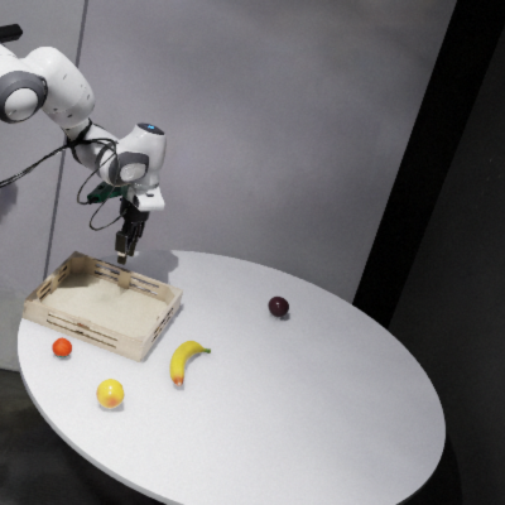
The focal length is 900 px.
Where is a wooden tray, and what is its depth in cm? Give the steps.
Location: (62, 296)
Edges: (42, 281), (165, 327)
Size in pixels = sqrt((165 - 42)^2 + (327 - 281)^2) = 131 px
Real size ≈ 31.3 cm
Depth = focal length * real size / size in pixels = 900 * 31.3 / 131 = 215.0 cm
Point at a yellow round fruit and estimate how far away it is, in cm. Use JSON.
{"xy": [107, 389], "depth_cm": 185.0}
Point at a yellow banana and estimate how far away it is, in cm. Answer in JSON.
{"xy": [174, 370], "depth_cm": 198.2}
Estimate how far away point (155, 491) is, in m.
1.691
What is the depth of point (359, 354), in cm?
223.0
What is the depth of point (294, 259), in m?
2.820
